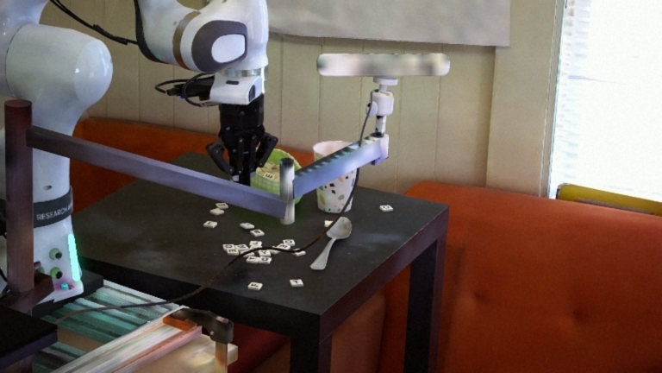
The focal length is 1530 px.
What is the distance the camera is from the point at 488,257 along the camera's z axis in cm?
292.4

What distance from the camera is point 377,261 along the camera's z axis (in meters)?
2.534

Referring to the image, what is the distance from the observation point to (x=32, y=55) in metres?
2.113

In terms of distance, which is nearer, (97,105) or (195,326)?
(195,326)

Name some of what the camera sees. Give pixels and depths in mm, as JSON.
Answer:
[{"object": "silver spoon", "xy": [345, 225], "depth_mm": 2643}]

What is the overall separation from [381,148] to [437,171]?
3.534ft

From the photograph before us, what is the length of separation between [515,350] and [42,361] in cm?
110.1

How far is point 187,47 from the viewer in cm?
241.8

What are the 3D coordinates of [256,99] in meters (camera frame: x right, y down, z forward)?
(-0.124, -0.144, 2.544)

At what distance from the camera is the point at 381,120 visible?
6.646 ft

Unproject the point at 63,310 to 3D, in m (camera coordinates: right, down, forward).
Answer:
(-0.391, 0.181, 2.233)

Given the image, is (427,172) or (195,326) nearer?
(195,326)

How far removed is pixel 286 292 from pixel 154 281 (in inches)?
8.55

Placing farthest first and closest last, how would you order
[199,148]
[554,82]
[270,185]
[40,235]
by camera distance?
[199,148], [554,82], [270,185], [40,235]

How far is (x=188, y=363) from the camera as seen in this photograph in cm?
215.9

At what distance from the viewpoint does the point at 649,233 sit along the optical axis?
9.301 feet

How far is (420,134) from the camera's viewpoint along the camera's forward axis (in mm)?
3086

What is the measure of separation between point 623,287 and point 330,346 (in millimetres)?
700
